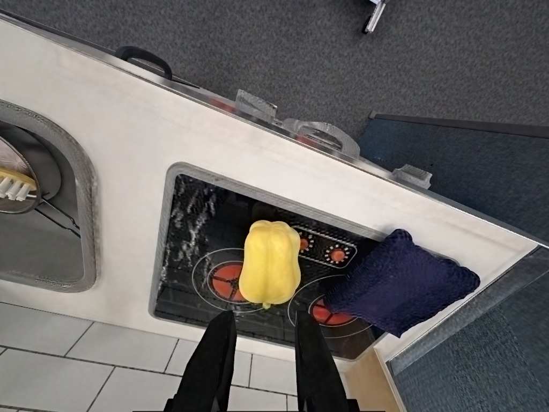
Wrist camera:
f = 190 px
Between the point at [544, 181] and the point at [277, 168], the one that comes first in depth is the point at [277, 168].
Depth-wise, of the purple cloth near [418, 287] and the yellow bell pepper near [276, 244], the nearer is the yellow bell pepper.
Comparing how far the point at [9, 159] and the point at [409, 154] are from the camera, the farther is the point at [409, 154].
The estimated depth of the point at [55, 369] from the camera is 7in.
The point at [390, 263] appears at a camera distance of 6in.
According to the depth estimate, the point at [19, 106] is 5in from the camera.
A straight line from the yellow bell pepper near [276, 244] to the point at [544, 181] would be 17in long.
